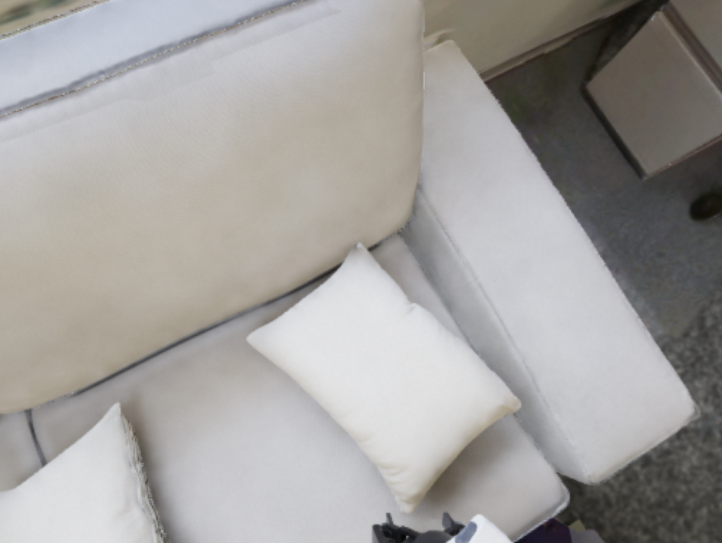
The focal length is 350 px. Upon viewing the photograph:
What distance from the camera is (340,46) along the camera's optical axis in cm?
43.8

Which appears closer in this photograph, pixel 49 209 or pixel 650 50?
pixel 49 209

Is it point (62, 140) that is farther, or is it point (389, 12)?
point (389, 12)

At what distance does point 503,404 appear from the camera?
1.885 feet

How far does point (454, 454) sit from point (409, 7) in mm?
629

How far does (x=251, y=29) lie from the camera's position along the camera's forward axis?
1.287ft

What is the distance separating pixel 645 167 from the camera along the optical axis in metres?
1.279

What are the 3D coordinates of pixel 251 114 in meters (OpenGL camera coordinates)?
(-0.133, 0.183, -0.423)

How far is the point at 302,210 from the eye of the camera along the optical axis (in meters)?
0.538

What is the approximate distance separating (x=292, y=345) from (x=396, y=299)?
0.196 metres

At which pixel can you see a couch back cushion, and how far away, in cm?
[20, 168], 34.7 cm

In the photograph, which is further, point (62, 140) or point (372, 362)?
point (372, 362)

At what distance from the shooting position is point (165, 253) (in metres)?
0.469

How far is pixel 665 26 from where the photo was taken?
108.8cm

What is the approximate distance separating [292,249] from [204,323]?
0.248 m

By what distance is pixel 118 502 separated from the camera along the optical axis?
49.3cm

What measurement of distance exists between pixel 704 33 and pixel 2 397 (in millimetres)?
1722

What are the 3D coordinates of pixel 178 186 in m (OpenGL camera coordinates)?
(-0.227, 0.103, -0.424)
